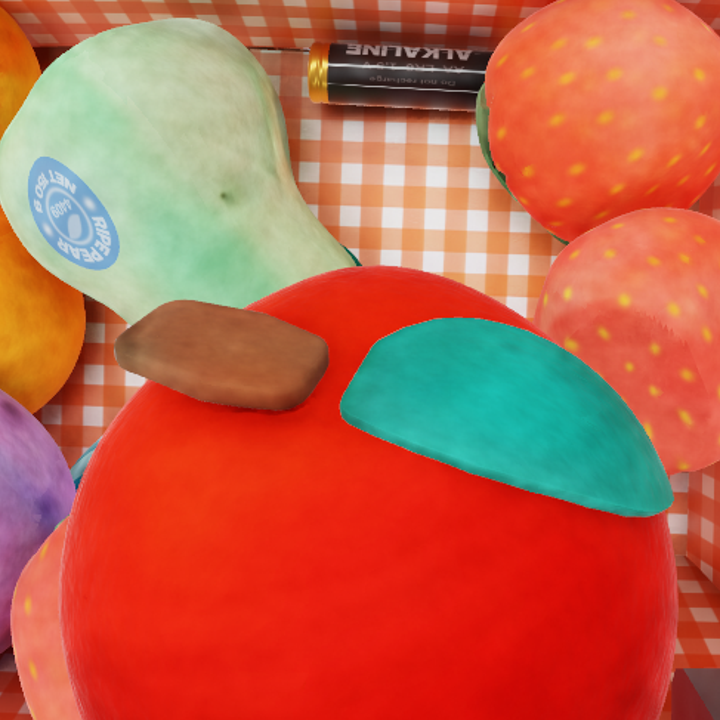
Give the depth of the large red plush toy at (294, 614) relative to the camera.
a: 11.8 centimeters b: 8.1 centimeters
b: 8.1 centimeters
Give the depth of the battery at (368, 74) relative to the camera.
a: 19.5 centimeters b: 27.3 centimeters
a: 19.5 centimeters
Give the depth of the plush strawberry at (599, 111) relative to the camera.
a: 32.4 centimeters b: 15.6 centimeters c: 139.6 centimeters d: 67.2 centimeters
b: 15.6 centimeters
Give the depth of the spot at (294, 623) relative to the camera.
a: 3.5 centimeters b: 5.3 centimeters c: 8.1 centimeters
c: 8.1 centimeters
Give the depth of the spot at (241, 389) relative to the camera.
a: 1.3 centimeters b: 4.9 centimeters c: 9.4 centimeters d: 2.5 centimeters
c: 9.4 centimeters
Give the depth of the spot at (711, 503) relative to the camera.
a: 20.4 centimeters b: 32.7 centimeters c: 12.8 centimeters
a: 20.4 centimeters
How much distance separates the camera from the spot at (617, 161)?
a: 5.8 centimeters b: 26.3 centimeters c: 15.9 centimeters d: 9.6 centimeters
c: 15.9 centimeters
